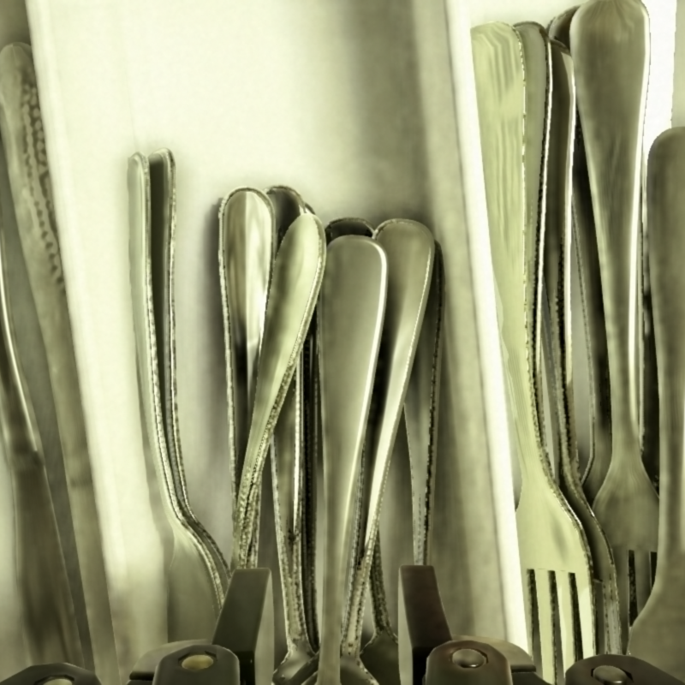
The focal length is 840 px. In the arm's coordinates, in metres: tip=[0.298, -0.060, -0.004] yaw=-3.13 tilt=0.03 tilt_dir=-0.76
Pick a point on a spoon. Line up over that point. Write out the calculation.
Spoon: pixel (354, 319)
Where the gripper would land: (341, 542)
Error right in the picture: about 0.004 m
Error up in the picture: about 0.055 m
Picture right, in the arm's axes = (cos(yaw), sin(yaw)) = (cos(-3.13), sin(-3.13)) = (-1.000, -0.012)
Picture up, in the arm's axes = (-sin(yaw), cos(yaw)) = (0.012, -1.000)
Move = error right * picture right + error up * picture up = 0.004 * (-1.000, -0.012) + 0.055 * (0.012, -1.000) = (-0.003, -0.055) m
Goal = tip + move = (0.298, -0.060) + (-0.003, -0.055) = (0.295, -0.115) m
Distance to move = sqrt((-0.003)^2 + (-0.055)^2) = 0.055 m
Lined up to begin with (within 0.02 m)? 0.055 >= 0.02, so no
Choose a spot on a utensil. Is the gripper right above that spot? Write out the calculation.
Utensil: pixel (678, 204)
Where the gripper would land: (341, 542)
Error right in the picture: about 0.087 m
Error up in the picture: about 0.085 m
Picture right, in the arm's axes = (cos(yaw), sin(yaw)) = (cos(-3.13), sin(-3.13)) = (-1.000, -0.012)
Picture up, in the arm's axes = (-sin(yaw), cos(yaw)) = (0.012, -1.000)
Move = error right * picture right + error up * picture up = 0.087 * (-1.000, -0.012) + 0.085 * (0.012, -1.000) = (-0.086, -0.086) m
Goal = tip + move = (0.298, -0.060) + (-0.086, -0.086) = (0.212, -0.146) m
Distance to move = sqrt((-0.086)^2 + (-0.086)^2) = 0.122 m
Lined up (within 0.02 m)? 0.122 >= 0.02, so no
